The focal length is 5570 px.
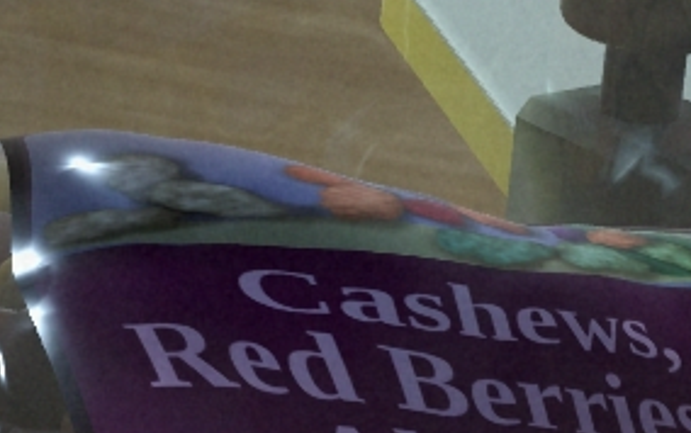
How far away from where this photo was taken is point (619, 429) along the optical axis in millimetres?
456

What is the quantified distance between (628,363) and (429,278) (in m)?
0.018

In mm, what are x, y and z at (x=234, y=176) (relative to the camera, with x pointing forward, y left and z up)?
(478, 9, 3)

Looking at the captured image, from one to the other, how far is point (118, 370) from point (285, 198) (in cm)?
3.4

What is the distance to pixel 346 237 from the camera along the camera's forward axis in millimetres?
469

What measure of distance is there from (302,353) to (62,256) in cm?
2.4

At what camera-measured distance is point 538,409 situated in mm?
454

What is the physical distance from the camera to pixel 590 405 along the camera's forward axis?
45.7 centimetres

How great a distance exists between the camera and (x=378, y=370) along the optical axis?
1.483ft

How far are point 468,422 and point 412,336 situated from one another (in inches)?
0.43

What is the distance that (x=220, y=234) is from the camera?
0.465 meters

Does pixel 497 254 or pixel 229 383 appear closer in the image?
pixel 229 383

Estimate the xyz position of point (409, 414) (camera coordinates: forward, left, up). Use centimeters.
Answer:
(44.9, -0.5, -1.6)

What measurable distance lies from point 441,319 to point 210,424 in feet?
0.091

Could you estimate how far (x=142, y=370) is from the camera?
1.467ft

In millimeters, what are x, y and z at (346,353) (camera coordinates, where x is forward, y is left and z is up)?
(453, 0, -11)

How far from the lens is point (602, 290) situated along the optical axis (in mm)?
473

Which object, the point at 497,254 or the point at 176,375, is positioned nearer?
the point at 176,375

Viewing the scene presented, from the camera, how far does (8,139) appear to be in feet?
1.596

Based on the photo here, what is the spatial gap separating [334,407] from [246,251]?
2.2 cm
